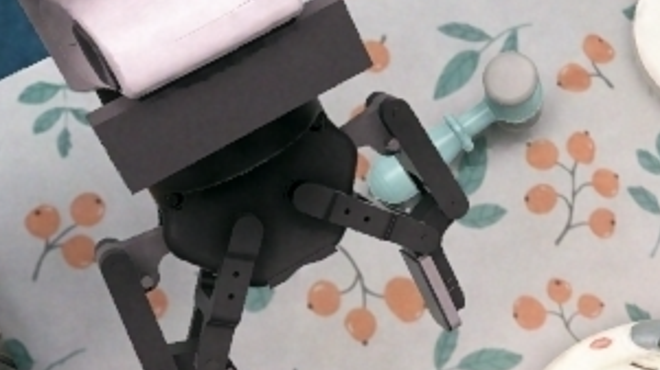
Point column 476, row 213 — depth in inches? No need to be exact. 30
Is the white tape roll located at column 658, row 5 in excess of 10 inches from the lens? yes
Depth reading at the light blue toy hammer located at column 505, row 99 in inches? No need to be exact. 28
Is the distance from the camera to point column 397, row 228 greater than the distance to point column 538, row 290? no
